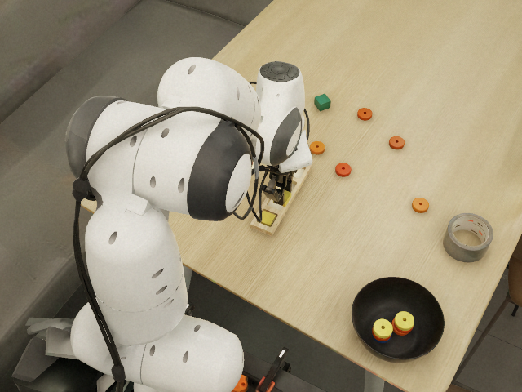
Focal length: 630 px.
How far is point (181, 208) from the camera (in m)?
0.688
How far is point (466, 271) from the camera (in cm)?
130.7
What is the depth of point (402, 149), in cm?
152.2
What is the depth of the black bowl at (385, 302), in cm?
113.8
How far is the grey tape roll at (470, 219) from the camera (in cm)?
132.3
